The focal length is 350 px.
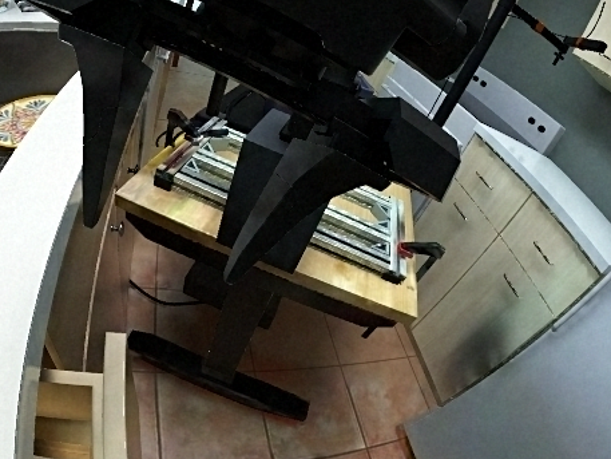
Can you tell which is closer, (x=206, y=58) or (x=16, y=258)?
(x=206, y=58)

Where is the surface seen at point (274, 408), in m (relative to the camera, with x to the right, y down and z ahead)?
(-0.095, 0.546, 0.980)

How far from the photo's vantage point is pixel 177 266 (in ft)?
4.526

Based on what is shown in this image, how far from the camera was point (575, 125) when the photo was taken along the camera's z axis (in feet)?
4.351

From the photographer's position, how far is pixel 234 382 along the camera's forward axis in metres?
0.975

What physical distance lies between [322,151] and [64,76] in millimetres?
943

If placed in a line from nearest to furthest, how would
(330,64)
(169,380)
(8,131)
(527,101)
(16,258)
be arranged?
1. (330,64)
2. (16,258)
3. (8,131)
4. (169,380)
5. (527,101)

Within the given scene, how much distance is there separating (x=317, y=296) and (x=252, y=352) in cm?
71.5

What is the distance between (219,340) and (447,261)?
3.121ft

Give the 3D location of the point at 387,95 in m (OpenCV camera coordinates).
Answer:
(0.443, -0.730, 1.797)

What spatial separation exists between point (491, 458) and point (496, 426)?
108 mm

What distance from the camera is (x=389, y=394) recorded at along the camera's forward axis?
127.6 centimetres

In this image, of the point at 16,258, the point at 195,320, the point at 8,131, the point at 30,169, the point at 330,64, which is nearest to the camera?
the point at 330,64

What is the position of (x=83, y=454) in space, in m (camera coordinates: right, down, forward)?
(-0.205, 0.205, 0.233)

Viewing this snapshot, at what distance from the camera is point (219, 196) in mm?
621

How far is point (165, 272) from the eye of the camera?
4.388 feet

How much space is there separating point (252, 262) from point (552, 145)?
1.837 metres

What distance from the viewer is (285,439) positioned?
1.014 metres

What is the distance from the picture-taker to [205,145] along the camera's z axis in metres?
0.720

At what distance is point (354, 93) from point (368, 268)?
350 mm

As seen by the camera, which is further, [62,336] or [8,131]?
[8,131]

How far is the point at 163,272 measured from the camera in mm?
1335
